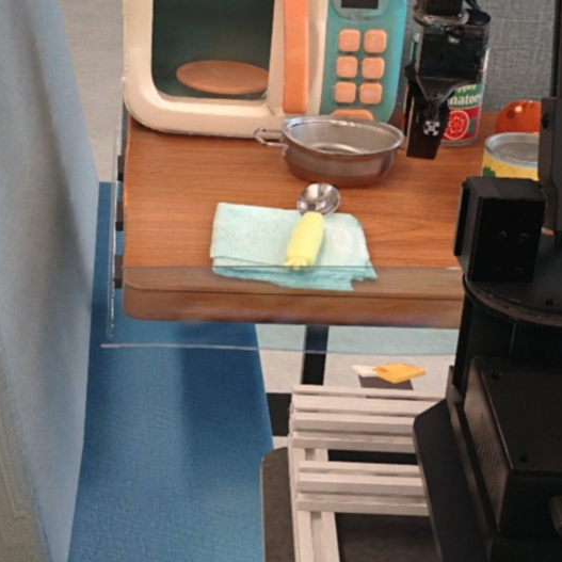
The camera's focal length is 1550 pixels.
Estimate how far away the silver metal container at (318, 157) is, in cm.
123.3
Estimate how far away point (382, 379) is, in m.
0.929
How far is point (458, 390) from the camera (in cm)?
84.9
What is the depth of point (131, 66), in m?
1.258
